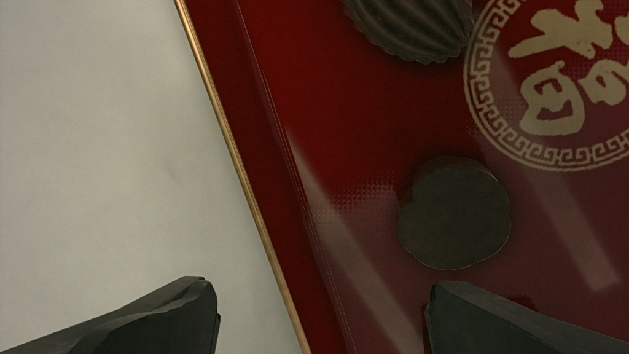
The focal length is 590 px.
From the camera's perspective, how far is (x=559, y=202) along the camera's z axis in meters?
0.160

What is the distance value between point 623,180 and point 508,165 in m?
0.030

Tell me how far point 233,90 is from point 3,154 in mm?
77

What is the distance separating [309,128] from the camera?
156 mm

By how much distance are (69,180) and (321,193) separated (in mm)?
74

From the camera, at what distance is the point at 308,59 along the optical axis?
14.9cm

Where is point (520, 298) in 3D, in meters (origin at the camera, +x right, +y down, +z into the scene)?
(0.060, 0.035, 0.172)

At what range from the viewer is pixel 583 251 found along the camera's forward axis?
165 mm

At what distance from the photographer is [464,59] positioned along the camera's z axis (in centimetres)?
14.7

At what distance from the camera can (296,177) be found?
162 mm

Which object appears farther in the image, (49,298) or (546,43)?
(49,298)

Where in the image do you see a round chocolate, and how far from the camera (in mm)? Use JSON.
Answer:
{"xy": [464, 220], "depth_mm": 148}

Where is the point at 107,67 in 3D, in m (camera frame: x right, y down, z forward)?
(-0.055, -0.029, 0.158)

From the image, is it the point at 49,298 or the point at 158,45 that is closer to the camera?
the point at 158,45

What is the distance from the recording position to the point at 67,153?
16.8 centimetres

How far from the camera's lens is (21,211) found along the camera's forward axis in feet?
0.581

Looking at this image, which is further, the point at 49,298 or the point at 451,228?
the point at 49,298

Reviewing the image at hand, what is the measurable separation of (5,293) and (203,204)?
0.075m
